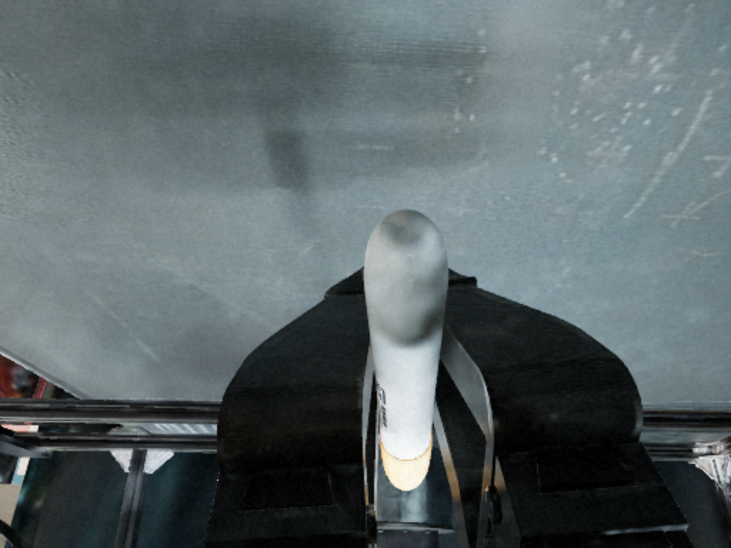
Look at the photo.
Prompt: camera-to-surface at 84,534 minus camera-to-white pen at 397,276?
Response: 25.7 inches

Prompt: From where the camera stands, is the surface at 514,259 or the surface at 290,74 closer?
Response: The surface at 290,74

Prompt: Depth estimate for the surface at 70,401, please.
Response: 22.4 inches

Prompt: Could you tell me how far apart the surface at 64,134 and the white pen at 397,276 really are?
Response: 7.8 inches

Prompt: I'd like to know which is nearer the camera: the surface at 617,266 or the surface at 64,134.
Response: The surface at 64,134

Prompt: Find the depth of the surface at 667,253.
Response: 11.3 inches

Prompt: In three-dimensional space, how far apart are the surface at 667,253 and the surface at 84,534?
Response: 29.9 inches

